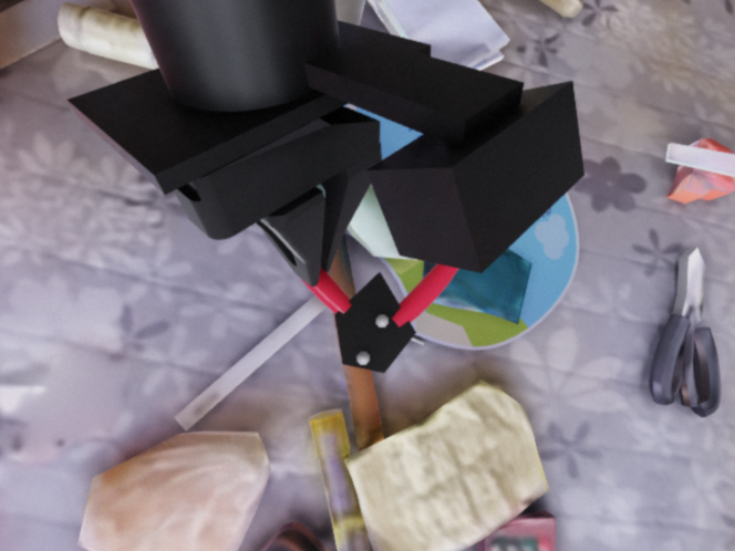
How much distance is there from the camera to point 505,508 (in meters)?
0.251

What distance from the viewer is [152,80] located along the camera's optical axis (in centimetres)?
13.6

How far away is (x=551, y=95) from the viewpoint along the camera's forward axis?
81 mm

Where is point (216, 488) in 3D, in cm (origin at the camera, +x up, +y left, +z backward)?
(-11.3, 8.0, -21.9)

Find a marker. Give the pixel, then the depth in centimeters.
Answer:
(340, 495), 24.0 centimeters

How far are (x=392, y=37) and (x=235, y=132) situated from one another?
78mm

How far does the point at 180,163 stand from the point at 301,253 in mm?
65

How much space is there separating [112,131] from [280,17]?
5.6 cm

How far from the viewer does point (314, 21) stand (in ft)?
0.360

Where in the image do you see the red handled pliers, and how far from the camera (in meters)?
[366,343], 0.201 meters

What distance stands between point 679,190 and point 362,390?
0.295m

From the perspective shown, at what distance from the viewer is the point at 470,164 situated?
70mm

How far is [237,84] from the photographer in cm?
11.0

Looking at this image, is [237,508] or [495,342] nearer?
[237,508]

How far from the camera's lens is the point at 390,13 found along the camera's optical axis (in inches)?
11.37

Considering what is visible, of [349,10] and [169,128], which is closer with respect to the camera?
[169,128]

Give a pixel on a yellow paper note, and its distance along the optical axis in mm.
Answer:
[425,499], 248 mm

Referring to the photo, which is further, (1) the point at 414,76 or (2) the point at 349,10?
(2) the point at 349,10

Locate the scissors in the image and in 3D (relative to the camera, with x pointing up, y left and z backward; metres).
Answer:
[675, 351], at (-0.054, -0.222, -0.287)

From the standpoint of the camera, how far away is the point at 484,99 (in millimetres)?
78

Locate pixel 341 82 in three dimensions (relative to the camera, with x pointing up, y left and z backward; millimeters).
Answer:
(45, 6, -92)
